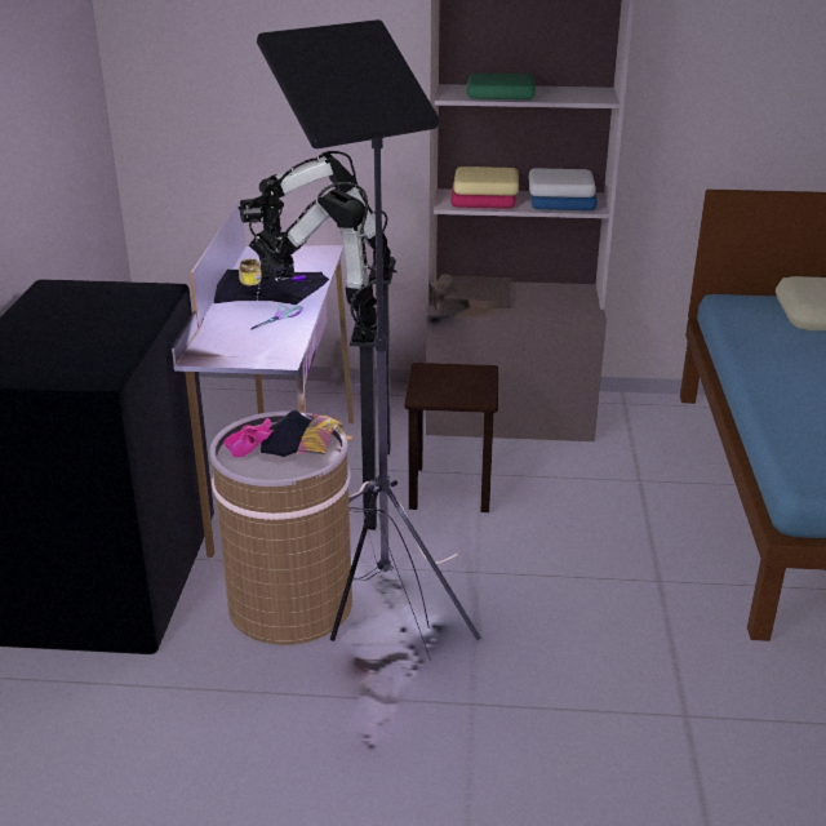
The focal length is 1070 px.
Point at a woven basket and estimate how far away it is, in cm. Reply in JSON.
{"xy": [294, 555], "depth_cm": 308.5}
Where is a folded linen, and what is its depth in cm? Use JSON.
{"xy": [485, 177], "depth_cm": 398.1}
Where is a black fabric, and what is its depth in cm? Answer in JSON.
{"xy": [231, 292], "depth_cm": 366.2}
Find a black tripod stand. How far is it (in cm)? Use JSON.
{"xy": [358, 70], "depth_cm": 284.4}
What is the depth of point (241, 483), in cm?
297.7
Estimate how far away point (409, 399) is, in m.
3.669
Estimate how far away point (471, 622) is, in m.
3.269
